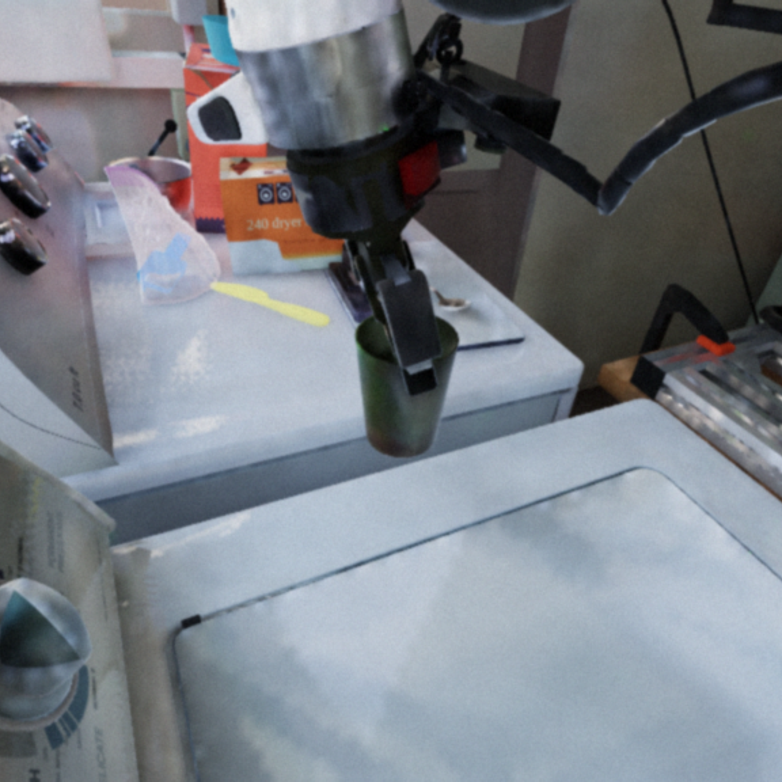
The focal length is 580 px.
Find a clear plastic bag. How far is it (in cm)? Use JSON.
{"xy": [189, 258], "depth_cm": 69.3}
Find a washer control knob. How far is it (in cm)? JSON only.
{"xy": [40, 653], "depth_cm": 25.1}
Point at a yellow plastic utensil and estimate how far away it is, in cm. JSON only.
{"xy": [293, 310], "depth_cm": 70.8}
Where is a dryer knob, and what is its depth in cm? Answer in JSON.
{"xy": [7, 173], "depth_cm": 61.7}
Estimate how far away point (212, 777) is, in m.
0.316
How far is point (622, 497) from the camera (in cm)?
51.4
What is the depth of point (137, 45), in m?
1.028
